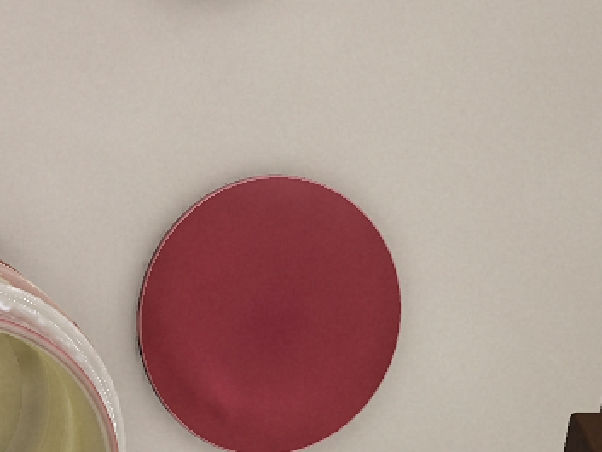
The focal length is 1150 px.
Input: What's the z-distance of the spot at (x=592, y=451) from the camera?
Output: 92 mm.
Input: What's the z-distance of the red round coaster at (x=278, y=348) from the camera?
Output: 371 mm.
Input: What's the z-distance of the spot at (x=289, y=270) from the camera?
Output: 370 mm.
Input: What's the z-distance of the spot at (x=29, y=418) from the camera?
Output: 337 mm.
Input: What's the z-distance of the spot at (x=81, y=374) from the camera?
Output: 255 mm.
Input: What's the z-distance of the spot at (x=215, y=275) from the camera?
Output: 360 mm.
